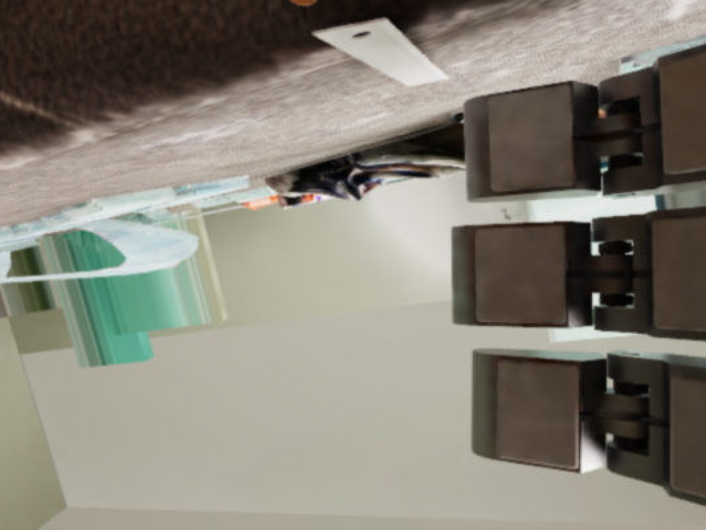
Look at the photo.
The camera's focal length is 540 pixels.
Is the camera closer to the multicoloured patterned cloth near (440, 160) than to the point at (511, 19)?

no

the camera and the point at (534, 264) more than 3 in apart?

yes

Does the gap between the lens and the point at (652, 216) exceed 2 in?

yes

What is the distance between the camera and the point at (121, 0)? Measure in inches. No need to be exact. Digits only.

6

What's the camera's distance to the point at (178, 231)? Measure in inches. No need to be exact. Digits only.

25

What's the distance to the point at (662, 48) from the camera position? Measure in inches. No need to be exact. Digits only.

11

does the point at (452, 24) exceed 10 in in distance from the camera

no

